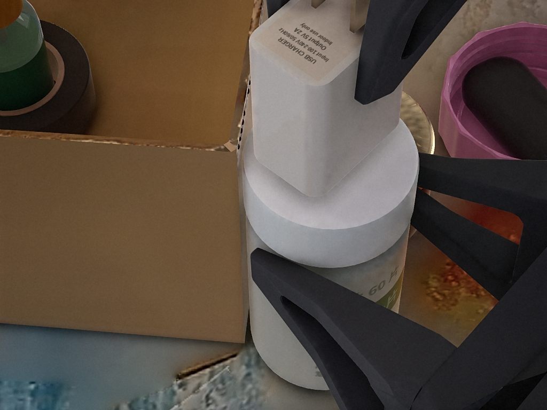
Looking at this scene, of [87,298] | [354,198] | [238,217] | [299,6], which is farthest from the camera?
[87,298]

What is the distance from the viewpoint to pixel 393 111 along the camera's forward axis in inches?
14.73

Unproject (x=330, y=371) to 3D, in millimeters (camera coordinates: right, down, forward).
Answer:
(17, 49, 400)

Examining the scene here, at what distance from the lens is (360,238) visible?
0.382 meters

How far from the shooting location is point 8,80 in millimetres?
489

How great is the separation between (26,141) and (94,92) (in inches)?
5.66

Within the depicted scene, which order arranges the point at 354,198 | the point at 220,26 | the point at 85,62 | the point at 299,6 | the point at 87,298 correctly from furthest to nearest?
the point at 220,26 > the point at 85,62 > the point at 87,298 > the point at 354,198 > the point at 299,6

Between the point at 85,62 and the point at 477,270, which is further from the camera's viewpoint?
the point at 85,62

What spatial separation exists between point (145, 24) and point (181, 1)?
0.062ft

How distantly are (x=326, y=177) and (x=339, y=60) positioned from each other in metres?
0.040

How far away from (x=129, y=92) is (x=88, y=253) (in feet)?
0.377

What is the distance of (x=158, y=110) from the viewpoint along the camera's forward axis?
52.5 centimetres

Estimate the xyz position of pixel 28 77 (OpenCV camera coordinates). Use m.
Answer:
(-0.089, -0.046, 0.493)

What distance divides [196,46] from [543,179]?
19.7 centimetres

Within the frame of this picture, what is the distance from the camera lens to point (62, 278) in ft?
1.467

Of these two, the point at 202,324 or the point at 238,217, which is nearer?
the point at 238,217

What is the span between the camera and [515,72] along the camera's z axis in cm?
52.0

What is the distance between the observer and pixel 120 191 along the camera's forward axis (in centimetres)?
40.2

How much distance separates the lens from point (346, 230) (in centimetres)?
37.8

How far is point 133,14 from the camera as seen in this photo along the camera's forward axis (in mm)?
554

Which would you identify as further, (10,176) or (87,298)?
(87,298)

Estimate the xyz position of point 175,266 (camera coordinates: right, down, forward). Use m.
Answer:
(-0.031, 0.020, 0.434)

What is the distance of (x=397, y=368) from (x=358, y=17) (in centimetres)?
9.0
